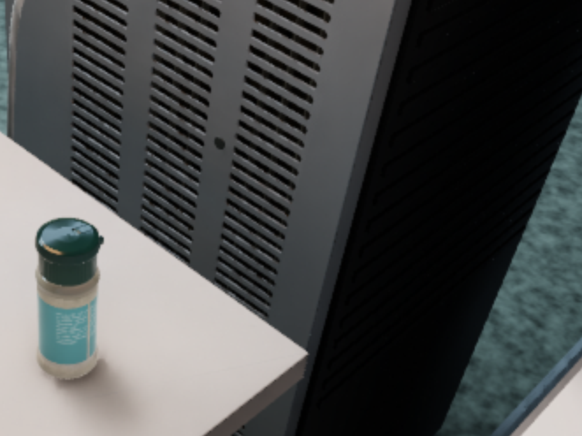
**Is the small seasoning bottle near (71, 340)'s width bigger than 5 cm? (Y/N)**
N

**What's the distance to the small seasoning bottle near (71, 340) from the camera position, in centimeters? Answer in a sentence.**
It's roughly 58 cm from the lens.

